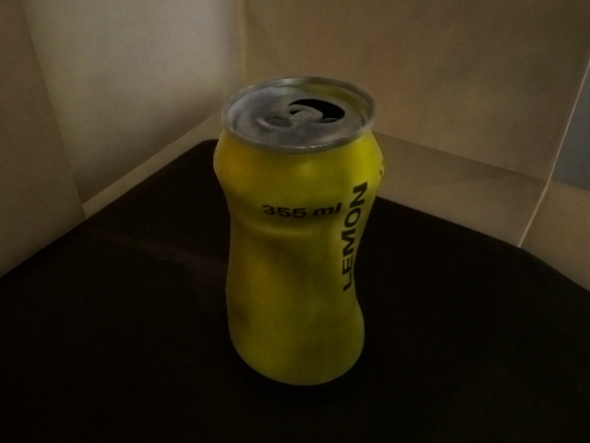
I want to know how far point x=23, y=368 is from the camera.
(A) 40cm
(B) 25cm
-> (B)
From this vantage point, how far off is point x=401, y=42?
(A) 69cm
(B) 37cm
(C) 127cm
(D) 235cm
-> (B)
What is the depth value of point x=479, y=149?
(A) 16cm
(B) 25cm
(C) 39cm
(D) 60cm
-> (C)
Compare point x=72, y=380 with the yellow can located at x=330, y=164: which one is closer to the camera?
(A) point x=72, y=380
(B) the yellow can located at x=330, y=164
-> (B)
